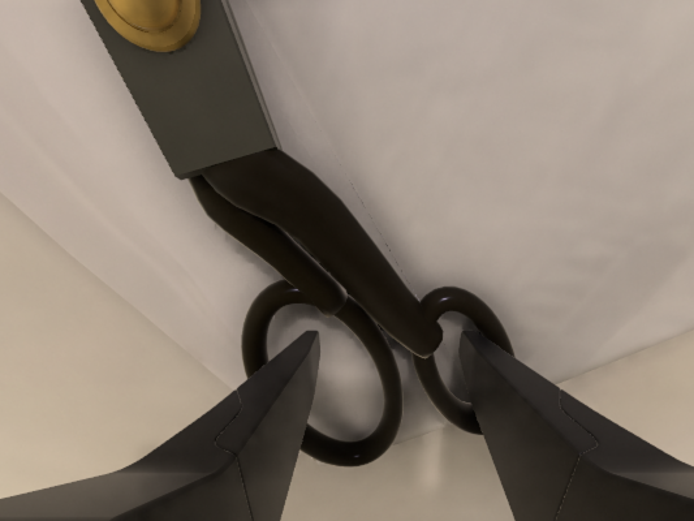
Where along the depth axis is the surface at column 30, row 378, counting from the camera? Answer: approx. 12.7 centimeters
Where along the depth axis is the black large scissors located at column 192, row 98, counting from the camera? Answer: approx. 6.3 centimeters
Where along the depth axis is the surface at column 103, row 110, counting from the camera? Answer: approx. 8.1 centimeters
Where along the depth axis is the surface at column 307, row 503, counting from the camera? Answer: approx. 15.0 centimeters
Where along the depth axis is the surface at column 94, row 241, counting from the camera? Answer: approx. 9.8 centimeters
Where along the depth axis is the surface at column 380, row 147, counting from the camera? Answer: approx. 7.8 centimeters
